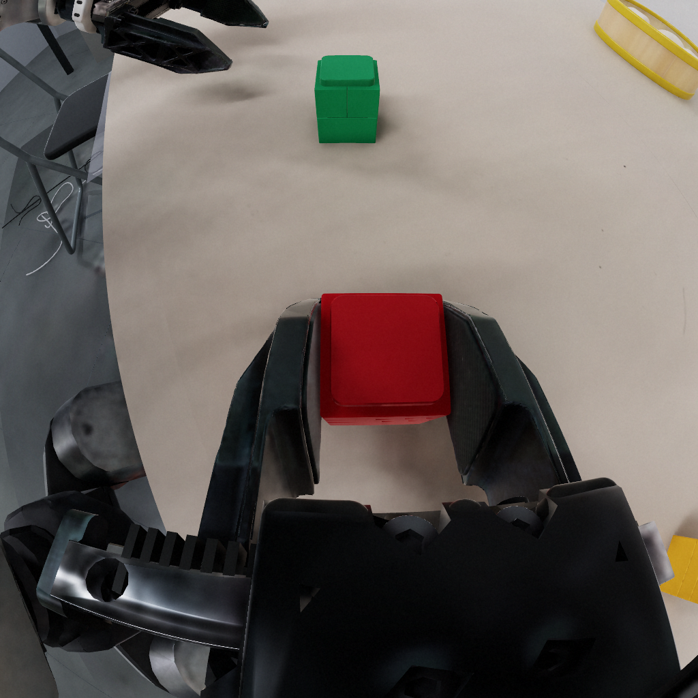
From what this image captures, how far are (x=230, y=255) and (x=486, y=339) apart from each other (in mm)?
131

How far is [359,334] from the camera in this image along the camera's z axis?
8.5cm

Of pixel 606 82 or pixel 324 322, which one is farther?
pixel 606 82

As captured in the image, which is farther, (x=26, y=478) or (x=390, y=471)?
(x=26, y=478)

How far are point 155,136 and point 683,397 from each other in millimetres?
363

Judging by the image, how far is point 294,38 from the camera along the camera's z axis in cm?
21.7

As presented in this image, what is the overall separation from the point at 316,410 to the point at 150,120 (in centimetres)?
24.6

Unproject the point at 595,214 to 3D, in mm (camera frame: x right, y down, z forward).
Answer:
(148, -81, 172)

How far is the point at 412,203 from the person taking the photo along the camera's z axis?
0.169 m

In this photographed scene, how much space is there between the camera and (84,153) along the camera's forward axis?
122.2 centimetres

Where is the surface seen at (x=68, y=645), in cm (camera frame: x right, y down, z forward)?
(-23.0, 24.3, 15.9)

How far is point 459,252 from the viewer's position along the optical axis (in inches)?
6.39

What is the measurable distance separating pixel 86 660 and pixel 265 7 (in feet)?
5.643

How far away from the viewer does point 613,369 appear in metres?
0.148

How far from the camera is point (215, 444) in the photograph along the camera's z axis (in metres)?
0.139

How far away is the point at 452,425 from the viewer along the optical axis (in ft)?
0.272

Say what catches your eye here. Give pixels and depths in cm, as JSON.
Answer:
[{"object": "green block", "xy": [347, 105], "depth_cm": 15.4}, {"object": "red block", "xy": [369, 382], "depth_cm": 8.2}]

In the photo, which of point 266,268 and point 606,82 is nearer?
point 266,268
